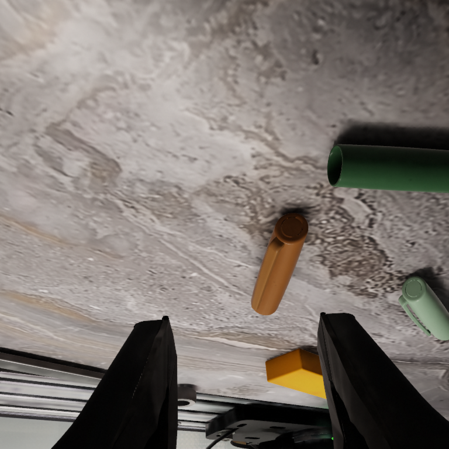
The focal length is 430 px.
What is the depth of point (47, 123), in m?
0.120
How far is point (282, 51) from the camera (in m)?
0.106
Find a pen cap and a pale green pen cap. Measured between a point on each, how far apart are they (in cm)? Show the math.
Pen cap: pixel (293, 233), depth ≈ 15.1 cm
Pale green pen cap: pixel (422, 301), depth ≈ 19.0 cm
Difference in the image plane ≈ 7.1 cm
Depth difference = 19.0 - 15.1 = 3.9 cm
Straight-line distance = sqrt(difference in the image plane^2 + depth difference^2) = sqrt(7.1^2 + 3.9^2) = 8.1 cm
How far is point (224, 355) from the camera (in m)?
0.265
